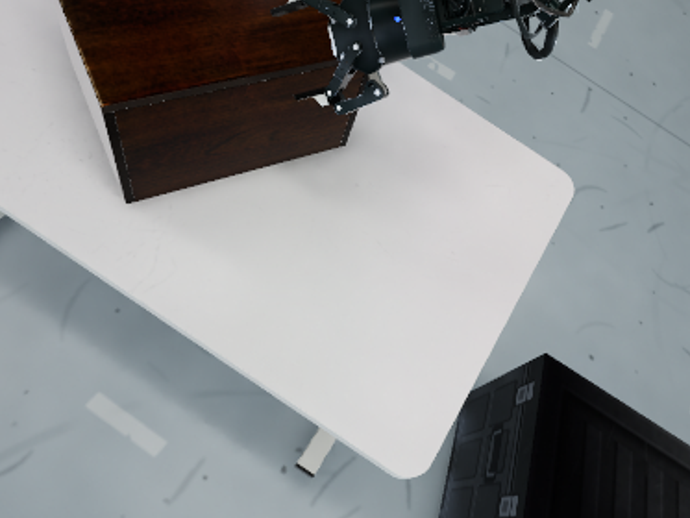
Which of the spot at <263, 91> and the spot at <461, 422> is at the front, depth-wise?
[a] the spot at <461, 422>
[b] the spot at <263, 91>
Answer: [b]
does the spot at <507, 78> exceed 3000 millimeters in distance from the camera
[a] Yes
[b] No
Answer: [b]
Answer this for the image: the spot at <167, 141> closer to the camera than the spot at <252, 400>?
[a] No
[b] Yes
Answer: [b]
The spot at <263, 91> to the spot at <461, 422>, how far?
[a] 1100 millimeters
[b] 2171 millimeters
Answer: [a]
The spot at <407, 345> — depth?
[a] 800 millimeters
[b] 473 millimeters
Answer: [a]
